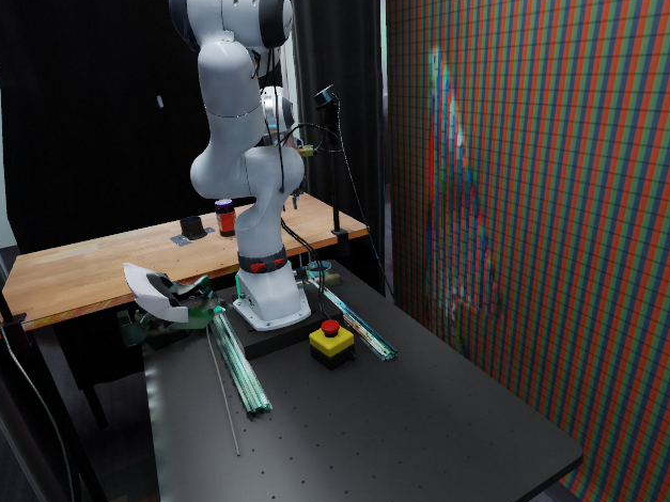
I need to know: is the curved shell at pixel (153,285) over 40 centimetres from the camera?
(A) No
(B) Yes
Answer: B
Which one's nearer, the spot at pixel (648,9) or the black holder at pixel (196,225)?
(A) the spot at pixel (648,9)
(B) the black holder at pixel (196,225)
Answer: A
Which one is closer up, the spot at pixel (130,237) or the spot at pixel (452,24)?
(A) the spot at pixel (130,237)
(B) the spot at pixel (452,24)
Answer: B
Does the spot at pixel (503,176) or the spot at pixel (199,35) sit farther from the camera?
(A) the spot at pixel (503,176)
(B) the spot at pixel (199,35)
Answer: A
